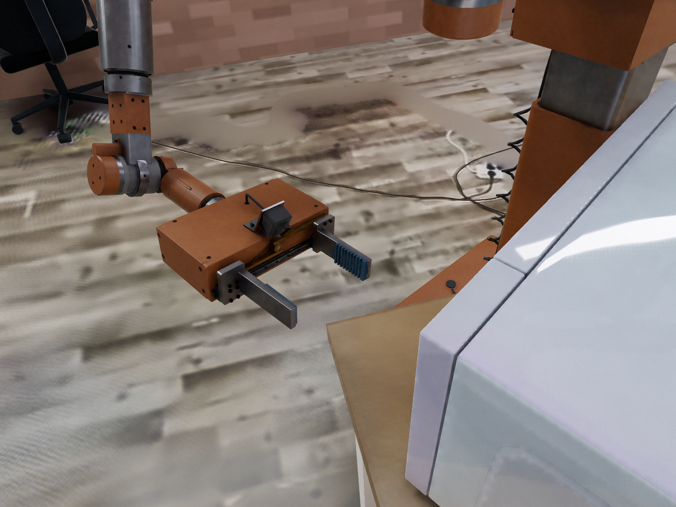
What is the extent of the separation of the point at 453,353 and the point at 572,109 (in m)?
0.596

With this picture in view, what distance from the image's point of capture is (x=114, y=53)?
52.5 cm

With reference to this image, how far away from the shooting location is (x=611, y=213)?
388 millimetres

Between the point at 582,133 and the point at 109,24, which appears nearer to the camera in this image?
the point at 109,24

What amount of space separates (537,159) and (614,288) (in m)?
0.546

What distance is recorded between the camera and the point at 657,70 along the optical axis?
0.721 metres

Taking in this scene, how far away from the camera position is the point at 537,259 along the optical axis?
358mm

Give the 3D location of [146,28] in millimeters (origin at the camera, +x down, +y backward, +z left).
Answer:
(-250, -538, 214)

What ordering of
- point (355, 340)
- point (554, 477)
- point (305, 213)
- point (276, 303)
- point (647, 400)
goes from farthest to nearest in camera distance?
point (355, 340), point (305, 213), point (276, 303), point (554, 477), point (647, 400)

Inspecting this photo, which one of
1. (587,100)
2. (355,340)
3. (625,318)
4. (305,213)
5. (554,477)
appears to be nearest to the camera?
(554,477)

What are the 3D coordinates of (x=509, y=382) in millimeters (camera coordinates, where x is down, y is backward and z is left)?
(77, -288, -102)

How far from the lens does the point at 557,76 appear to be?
73.5 centimetres

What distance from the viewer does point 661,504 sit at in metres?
0.246

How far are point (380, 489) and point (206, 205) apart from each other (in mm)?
355

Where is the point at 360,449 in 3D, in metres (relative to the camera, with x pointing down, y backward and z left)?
(0.224, -0.553, -0.026)

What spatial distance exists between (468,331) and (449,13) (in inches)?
11.49

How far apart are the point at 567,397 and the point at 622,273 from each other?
11.8 cm

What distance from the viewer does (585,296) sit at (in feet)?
1.085

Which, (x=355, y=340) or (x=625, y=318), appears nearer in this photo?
(x=625, y=318)

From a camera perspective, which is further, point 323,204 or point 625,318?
point 323,204

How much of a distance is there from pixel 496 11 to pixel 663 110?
212 mm

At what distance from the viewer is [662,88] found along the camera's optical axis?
0.528 m

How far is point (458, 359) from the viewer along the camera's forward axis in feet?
0.997
